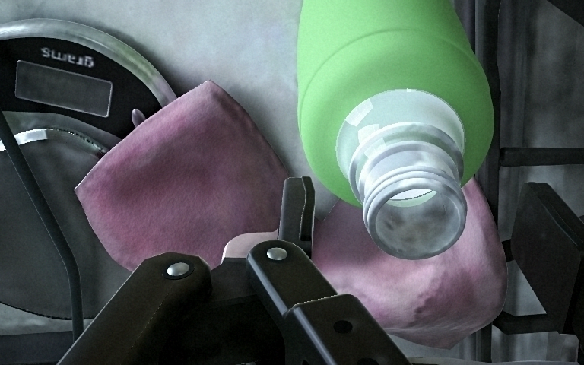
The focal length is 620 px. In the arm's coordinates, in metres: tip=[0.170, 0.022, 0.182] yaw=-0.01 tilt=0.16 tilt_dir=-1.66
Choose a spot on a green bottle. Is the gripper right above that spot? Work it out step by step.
Green bottle: pixel (405, 85)
Going straight down, the gripper lands at: (366, 2)
Gap right in the image ~ 0.001 m
Gap up in the image ~ 0.021 m, ignoring height (the point only appears below the landing spot because of the viewpoint)
Image right, in the arm's axes = (cos(yaw), sin(yaw)) = (cos(-0.01), sin(-0.01)) = (1.000, -0.010)
Image up, in the arm's axes = (-sin(yaw), cos(yaw)) = (0.010, 1.000)
Move = gap right * image right + gap up * image up = 0.001 * (1.000, -0.010) + 0.021 * (0.010, 1.000) = (0.001, 0.021) m
Goal = tip + move = (0.170, 0.022) + (0.001, 0.021) = (0.171, 0.043) m
Distance to move = sqrt(0.001**2 + 0.021**2) = 0.021 m
Lined up (within 0.02 m)? 0.021 >= 0.02, so no
